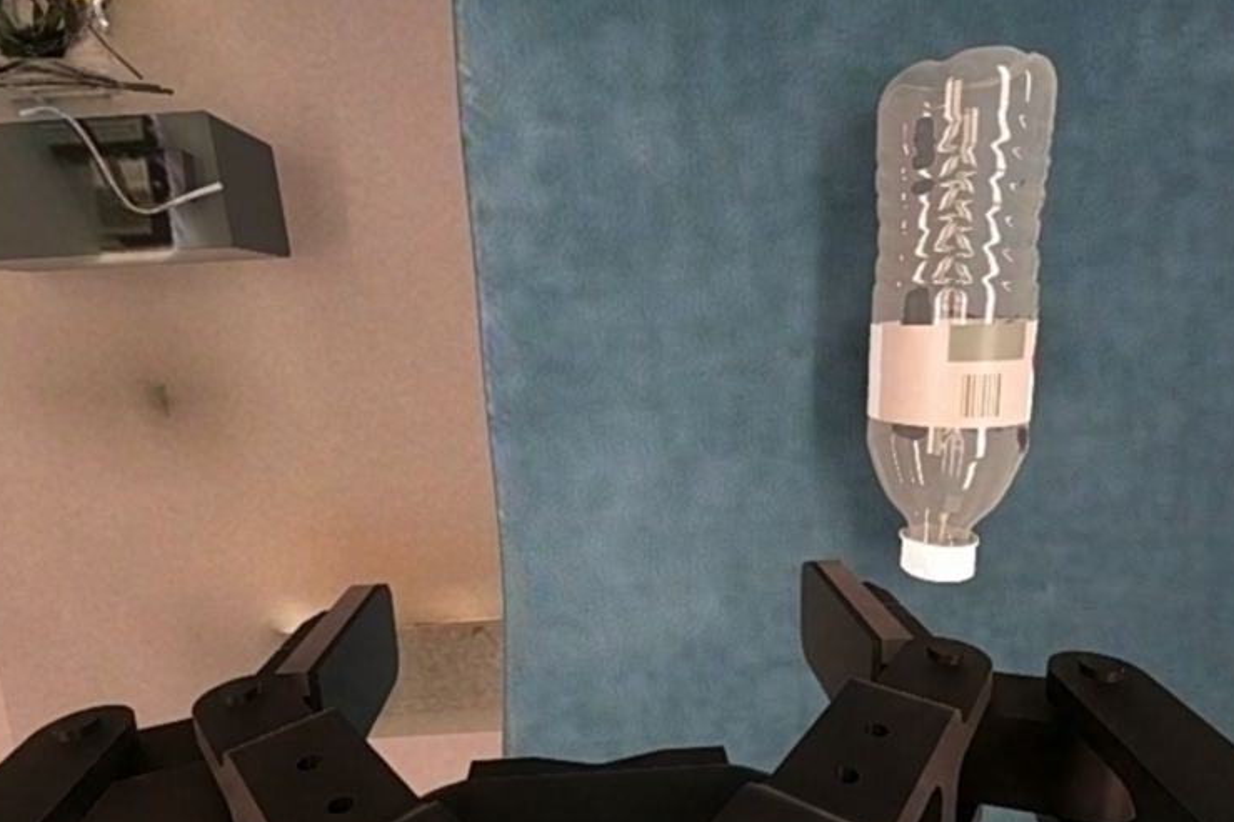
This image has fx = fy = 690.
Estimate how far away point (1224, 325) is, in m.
0.334
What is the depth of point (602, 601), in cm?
34.8
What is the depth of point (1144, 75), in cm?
31.1
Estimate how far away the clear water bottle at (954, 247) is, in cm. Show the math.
Actual span ≈ 19.6 cm
Edges: (931, 543), (971, 48)
Span in pixels = √((971 − 931)² + (543 − 48)²) = 497 px
Depth = focal length × actual span ÷ span in pixels = 690 × 19.6 ÷ 497 = 27.2 cm
